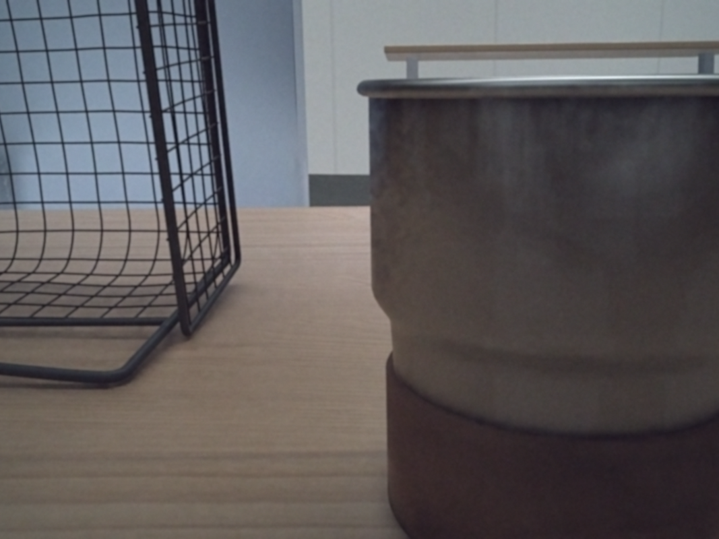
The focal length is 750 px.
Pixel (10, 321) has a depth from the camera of 26.3 cm.
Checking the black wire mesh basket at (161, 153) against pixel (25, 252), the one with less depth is the black wire mesh basket at (161, 153).
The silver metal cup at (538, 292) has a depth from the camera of 10.8 cm.
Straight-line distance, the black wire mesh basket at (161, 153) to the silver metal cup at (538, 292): 15.6 cm.
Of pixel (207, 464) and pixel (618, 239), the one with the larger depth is pixel (207, 464).
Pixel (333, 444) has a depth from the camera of 17.9 cm.
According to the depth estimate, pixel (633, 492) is 11.7 cm from the camera.
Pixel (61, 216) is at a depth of 50.9 cm.
